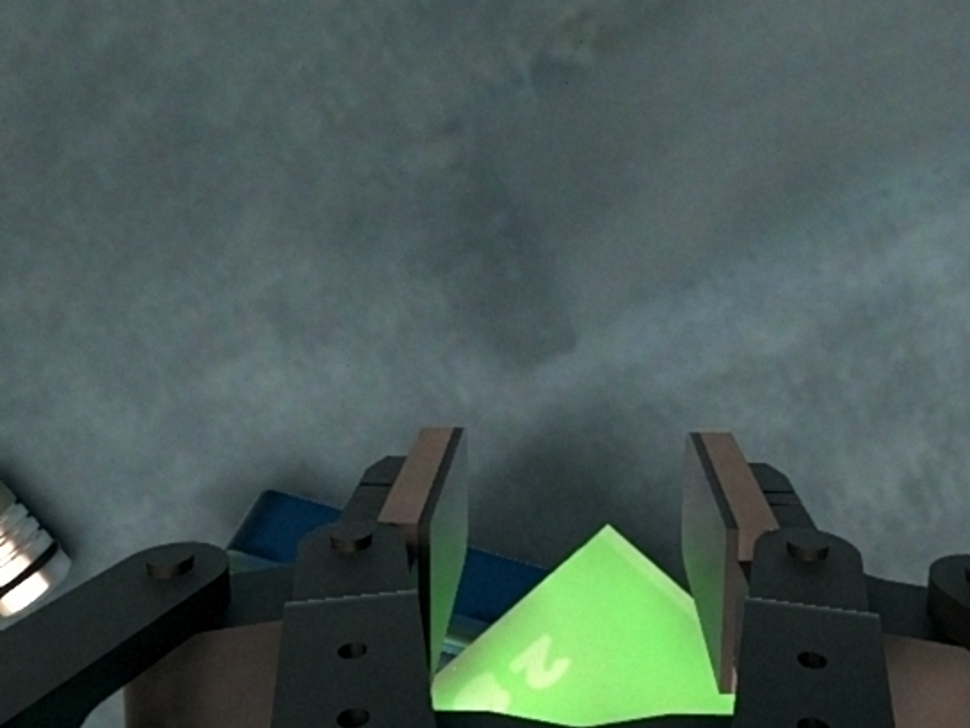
How much more must the gripper move forward for its fingers to be level with the point at column 614, row 2? Give it in centimetres. Digits only.
6.6
Sideways move to line up with the point at column 614, row 2, please. Give it in centimetres. Digits only. Count left as positive.
-0.8
What's the vertical misalignment between the gripper heading and the point at column 614, row 2, seen in the wrist cam? Give it in centimetres. Digits only. Positive means down.
-8.0
